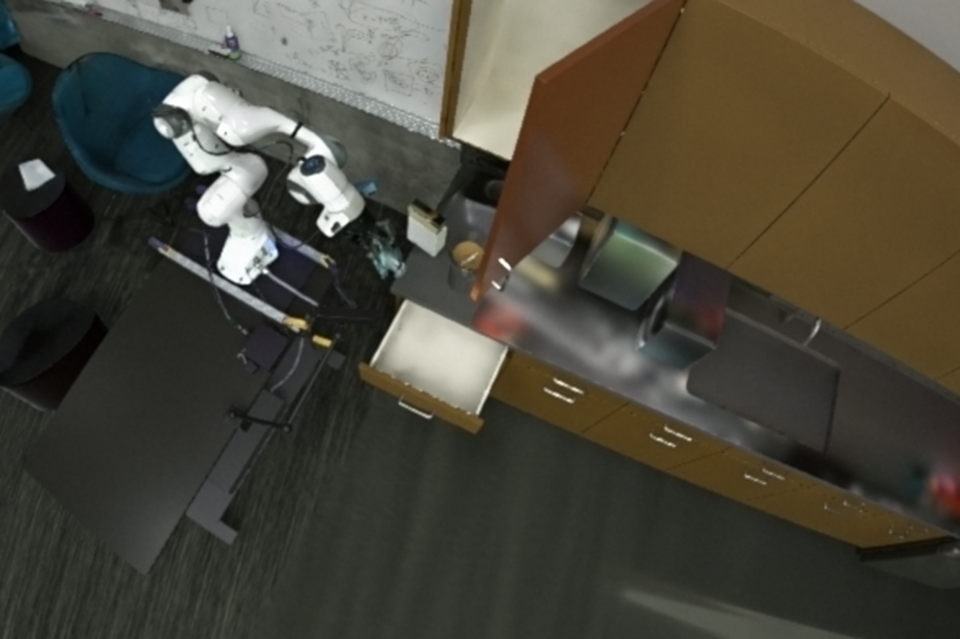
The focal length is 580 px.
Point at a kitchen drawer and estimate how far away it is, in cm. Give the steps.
Position in the image: (466, 372)
Endpoints: (382, 342), (488, 392)
Apparent size = √((488 - 382)² + (392 - 342)²) = 117 px
Physical size ≈ 42.2 cm
Distance = focal length × physical size / apparent size = 580 × 42.2 / 117 = 209.2 cm
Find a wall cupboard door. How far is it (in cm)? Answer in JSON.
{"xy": [541, 180], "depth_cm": 111.8}
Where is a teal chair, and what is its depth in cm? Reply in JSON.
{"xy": [134, 147], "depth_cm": 279.2}
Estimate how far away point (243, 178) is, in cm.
162.5
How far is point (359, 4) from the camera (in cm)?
199.5
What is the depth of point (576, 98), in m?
0.922
